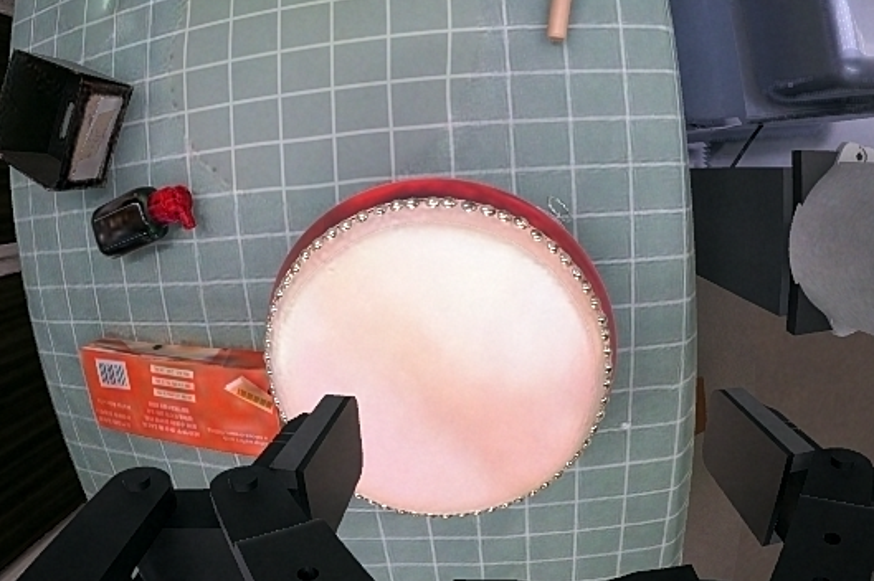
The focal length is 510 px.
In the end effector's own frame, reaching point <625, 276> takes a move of 99 mm right, 18 mm down and 294 mm forward.
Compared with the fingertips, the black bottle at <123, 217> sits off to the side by 333 mm left.
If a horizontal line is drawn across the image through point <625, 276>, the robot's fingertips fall below it.
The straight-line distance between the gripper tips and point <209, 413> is 388 mm.
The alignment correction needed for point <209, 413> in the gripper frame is 263 mm left and 137 mm down.
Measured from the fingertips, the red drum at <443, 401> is 181 mm away.
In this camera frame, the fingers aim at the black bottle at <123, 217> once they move up.
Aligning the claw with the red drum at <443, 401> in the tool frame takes 40 mm left and 68 mm down.
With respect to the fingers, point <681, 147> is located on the right.
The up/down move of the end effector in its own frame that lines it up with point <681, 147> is 91 mm up.
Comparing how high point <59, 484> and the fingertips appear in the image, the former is lower.
